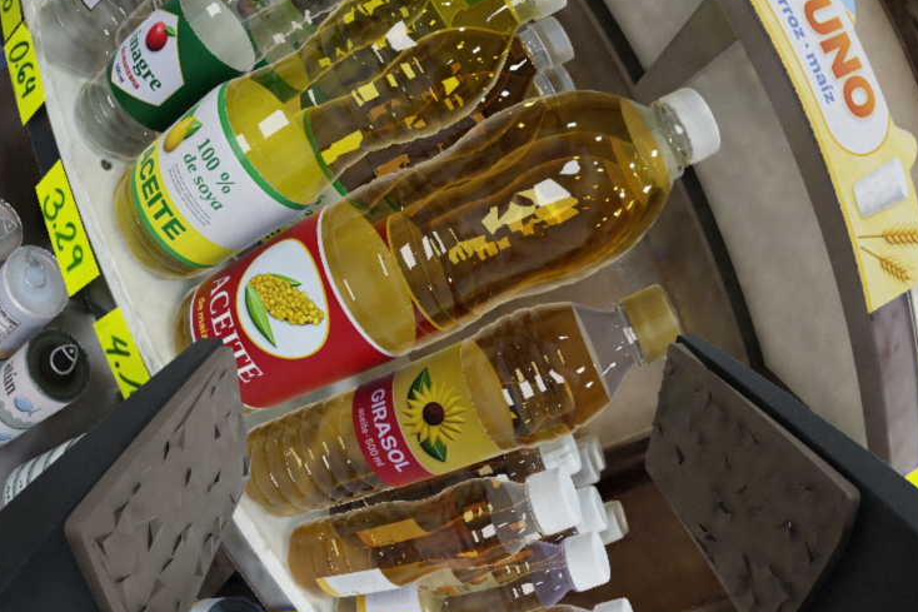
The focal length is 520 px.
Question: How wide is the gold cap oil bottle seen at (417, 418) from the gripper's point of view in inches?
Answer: 2 inches

